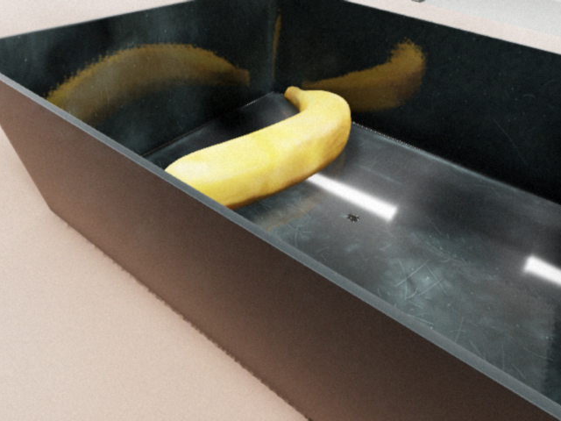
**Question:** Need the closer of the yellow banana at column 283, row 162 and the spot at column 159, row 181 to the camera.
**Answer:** The spot at column 159, row 181

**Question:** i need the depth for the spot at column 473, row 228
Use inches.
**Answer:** Approximately 9.2 inches

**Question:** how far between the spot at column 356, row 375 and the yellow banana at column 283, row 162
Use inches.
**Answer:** Approximately 5.9 inches

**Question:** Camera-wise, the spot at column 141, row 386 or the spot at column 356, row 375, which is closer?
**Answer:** The spot at column 356, row 375

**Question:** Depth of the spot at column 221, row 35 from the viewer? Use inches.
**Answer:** Approximately 11.1 inches

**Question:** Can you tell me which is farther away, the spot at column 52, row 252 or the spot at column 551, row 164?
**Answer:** The spot at column 551, row 164

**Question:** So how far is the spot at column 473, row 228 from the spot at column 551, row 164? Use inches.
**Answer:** Approximately 3.1 inches

